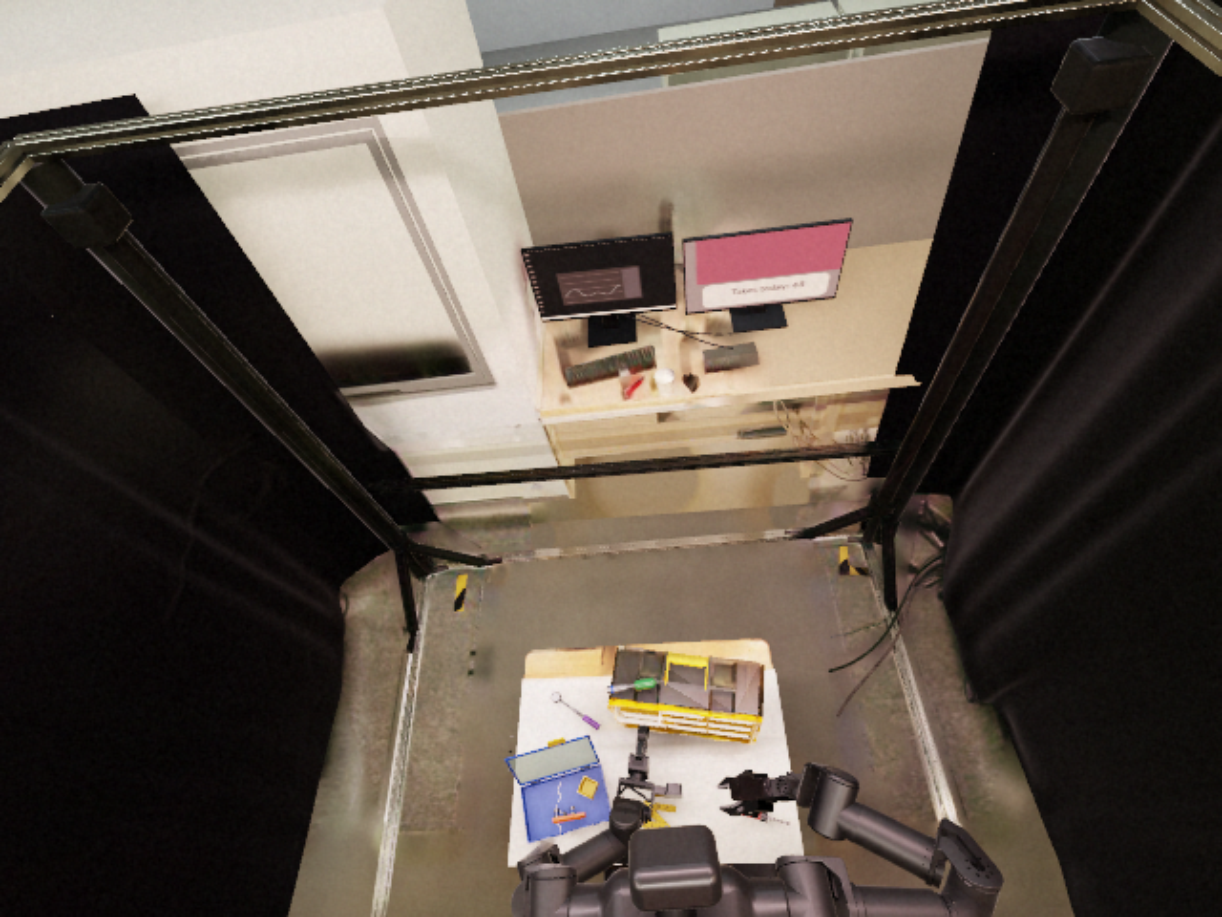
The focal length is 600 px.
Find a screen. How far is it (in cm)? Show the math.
Position in the image: (579, 281)
Edges: (536, 299), (675, 284)
Size in pixels = sqrt((675 - 536)^2 + (299 - 284)^2) = 140 px
Real size: about 55.7 cm
Distance = focal length * real size / size in pixels = 600 * 55.7 / 140 = 238.7 cm
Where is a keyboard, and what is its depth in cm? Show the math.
Position in the image: (573, 375)
Edges: (565, 379), (654, 356)
Size in pixels = sqrt((654 - 565)^2 + (379 - 356)^2) = 92 px
Real size: about 37.5 cm
Distance = focal length * real size / size in pixels = 600 * 37.5 / 92 = 244.6 cm
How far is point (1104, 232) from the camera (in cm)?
159.9
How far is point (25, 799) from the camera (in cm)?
138.7
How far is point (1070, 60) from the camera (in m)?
1.098
